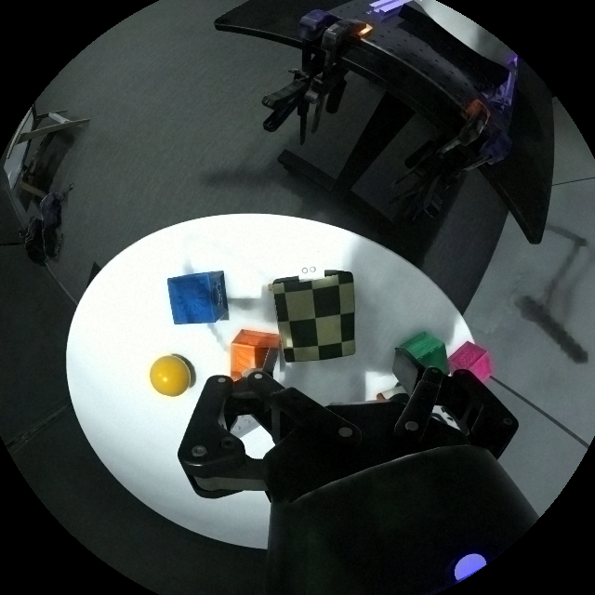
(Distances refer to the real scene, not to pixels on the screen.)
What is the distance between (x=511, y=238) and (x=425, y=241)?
0.64m

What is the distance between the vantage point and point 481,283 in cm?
101.9

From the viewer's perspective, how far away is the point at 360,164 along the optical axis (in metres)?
0.51

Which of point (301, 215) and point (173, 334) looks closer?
point (173, 334)

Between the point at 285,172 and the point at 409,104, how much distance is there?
0.87 metres

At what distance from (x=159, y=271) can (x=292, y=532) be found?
1.064ft

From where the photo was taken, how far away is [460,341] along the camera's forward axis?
300mm

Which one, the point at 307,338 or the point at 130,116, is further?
the point at 130,116

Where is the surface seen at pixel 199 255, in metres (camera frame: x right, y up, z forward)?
(-0.128, 0.055, 0.273)

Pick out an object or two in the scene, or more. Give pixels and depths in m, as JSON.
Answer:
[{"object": "round fruit", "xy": [168, 380], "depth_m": 0.245}, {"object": "blue cube", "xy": [202, 300], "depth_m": 0.231}]

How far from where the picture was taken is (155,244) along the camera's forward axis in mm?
269

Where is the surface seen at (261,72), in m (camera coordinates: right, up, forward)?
(-0.207, 1.298, 0.832)

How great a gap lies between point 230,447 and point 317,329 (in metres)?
0.15

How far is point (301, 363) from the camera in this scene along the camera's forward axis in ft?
0.98

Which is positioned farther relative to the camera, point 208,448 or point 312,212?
point 312,212

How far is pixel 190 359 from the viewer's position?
0.30 metres

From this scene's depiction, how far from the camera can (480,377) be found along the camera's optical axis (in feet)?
0.84

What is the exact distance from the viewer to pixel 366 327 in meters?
0.29
